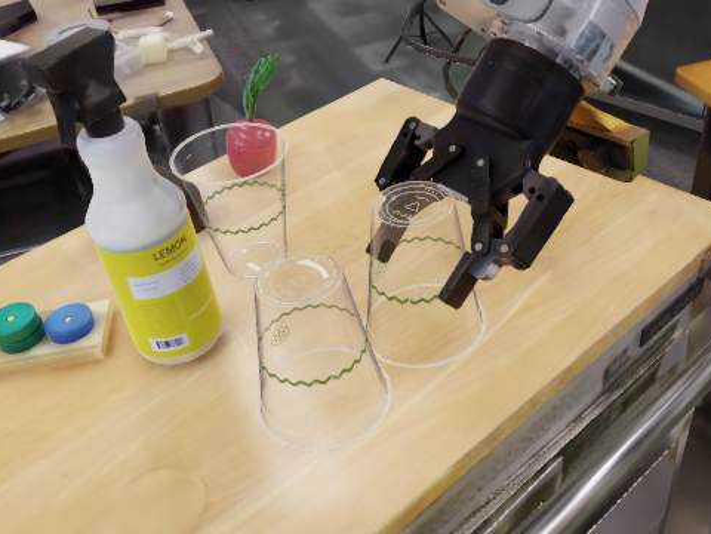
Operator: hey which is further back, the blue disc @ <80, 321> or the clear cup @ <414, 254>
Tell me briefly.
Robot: The blue disc is farther.
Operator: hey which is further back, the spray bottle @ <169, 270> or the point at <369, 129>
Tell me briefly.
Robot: The point at <369, 129> is farther.
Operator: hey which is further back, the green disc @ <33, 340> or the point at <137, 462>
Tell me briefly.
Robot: The green disc @ <33, 340> is farther.
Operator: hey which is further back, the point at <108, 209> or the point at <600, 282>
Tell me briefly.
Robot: The point at <600, 282> is farther.
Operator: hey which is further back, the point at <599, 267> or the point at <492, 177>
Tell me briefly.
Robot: The point at <599, 267> is farther.
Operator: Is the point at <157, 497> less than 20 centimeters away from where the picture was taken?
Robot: nope
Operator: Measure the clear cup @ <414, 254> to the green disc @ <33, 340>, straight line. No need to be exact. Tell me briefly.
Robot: ~31 centimeters
